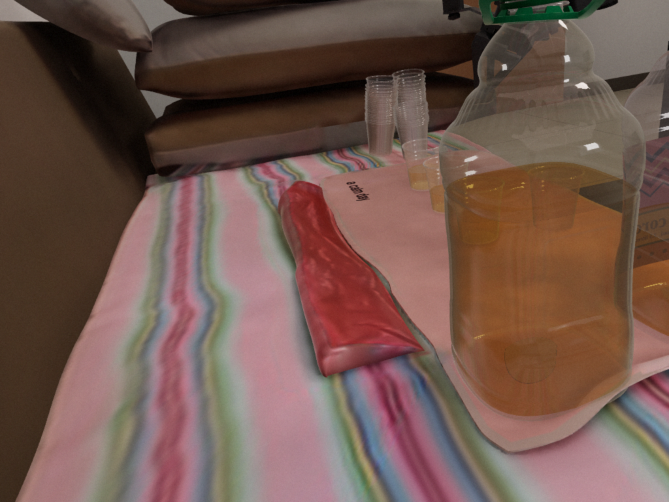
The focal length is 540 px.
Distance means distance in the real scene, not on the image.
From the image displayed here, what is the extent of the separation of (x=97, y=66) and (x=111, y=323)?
91.0 cm

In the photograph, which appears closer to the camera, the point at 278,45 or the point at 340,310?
the point at 340,310

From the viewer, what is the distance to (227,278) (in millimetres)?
682

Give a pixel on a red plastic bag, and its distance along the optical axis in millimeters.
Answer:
(330, 285), 595 millimeters

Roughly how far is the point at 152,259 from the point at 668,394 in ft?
2.105

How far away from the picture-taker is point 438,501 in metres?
0.334

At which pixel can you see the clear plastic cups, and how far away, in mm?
(390, 81), 1044 mm

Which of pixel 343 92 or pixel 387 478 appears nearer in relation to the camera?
pixel 387 478

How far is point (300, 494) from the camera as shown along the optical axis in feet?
1.147

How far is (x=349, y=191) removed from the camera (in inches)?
37.19

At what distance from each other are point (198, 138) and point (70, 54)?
1.014 feet

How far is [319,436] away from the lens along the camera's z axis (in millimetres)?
402

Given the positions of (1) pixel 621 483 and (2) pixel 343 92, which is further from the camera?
(2) pixel 343 92

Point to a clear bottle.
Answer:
[551, 331]

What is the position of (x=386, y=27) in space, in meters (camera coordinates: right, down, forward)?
(0.109, -0.469, 1.131)

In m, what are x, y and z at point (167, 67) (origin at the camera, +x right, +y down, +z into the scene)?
(-0.329, -0.362, 1.061)

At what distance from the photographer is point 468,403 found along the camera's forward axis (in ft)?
1.346

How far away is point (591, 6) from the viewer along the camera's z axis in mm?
294

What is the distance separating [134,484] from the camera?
380mm

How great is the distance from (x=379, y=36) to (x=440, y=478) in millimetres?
978
